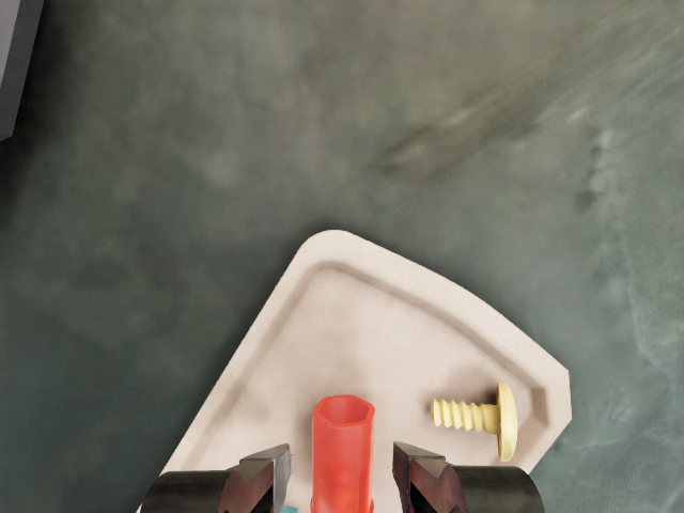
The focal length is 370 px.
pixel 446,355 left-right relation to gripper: right
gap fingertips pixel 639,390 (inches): 6.1
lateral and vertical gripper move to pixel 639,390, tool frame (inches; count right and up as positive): [5.9, 0.9]
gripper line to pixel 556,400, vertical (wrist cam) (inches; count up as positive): 0.9
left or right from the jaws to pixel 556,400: right
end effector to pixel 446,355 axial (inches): 0.4
